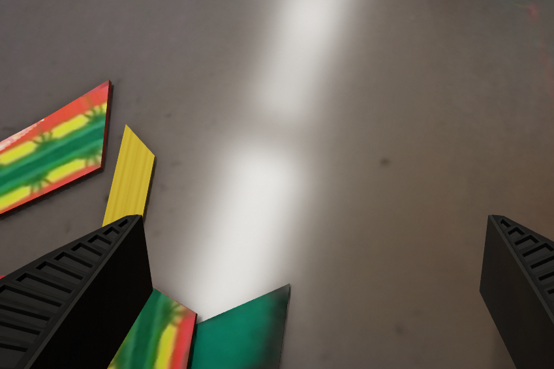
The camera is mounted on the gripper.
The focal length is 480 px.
side-to-side offset of the patterned strip located at (27, 173) from fingertips
(A) 176 millimetres right
(B) 176 millimetres left
=> (B) 176 millimetres left
Is the green strip located at (254, 330) on the gripper's line, within 40 millimetres?
(A) Yes
(B) No
=> (B) No
how far till the fingertips are even with the yellow strip located at (124, 186)
(A) 67 millimetres
(B) 108 millimetres
(C) 174 millimetres
=> (B) 108 millimetres
